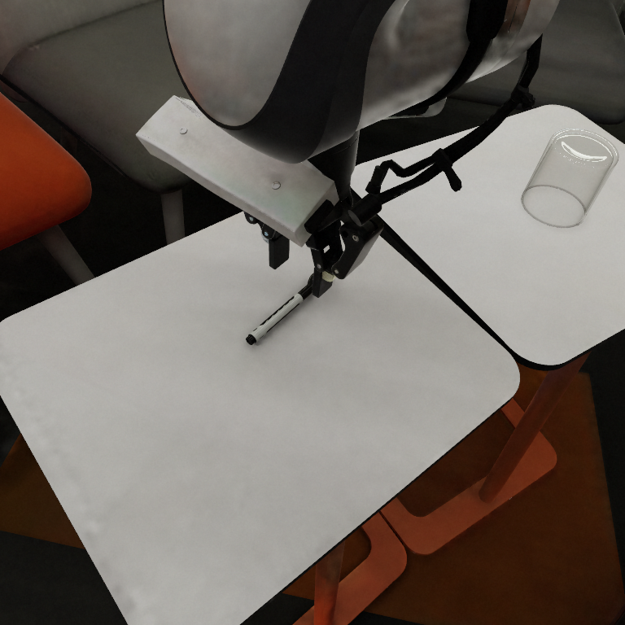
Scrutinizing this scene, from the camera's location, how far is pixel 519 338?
54.4 cm

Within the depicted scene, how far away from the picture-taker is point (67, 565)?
3.146ft

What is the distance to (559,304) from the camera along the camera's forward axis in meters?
0.575

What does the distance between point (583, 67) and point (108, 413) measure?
4.402 ft

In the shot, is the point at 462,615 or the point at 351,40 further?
the point at 462,615

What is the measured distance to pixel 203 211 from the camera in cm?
155.7

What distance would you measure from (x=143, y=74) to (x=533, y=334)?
0.996 metres

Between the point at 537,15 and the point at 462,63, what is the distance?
4.5cm

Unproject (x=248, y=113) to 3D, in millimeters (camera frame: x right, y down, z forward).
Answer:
(-23, -72, 192)

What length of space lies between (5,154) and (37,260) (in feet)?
1.694

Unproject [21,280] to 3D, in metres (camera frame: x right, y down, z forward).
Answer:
(-0.743, -0.082, 1.359)

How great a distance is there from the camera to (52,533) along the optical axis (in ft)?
3.247

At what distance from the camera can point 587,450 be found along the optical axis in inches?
45.59

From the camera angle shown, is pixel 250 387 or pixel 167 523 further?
pixel 250 387

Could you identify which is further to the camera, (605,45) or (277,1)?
(605,45)

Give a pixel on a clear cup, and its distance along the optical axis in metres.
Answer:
(571,180), 0.602 metres

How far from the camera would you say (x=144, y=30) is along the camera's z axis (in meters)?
1.263

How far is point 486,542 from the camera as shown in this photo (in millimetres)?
1026
